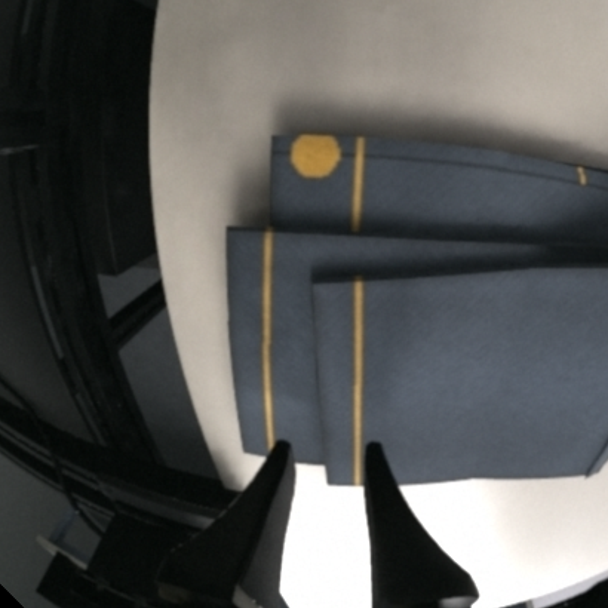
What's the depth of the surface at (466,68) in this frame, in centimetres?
8.5 centimetres

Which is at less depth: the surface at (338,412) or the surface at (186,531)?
the surface at (338,412)

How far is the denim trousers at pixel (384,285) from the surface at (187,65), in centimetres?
11.1 centimetres

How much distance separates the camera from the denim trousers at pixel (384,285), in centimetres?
10.7 centimetres

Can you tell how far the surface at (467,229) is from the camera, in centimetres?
10.2 centimetres

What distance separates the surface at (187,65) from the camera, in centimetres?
10.0 centimetres

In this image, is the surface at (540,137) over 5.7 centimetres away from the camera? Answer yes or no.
yes

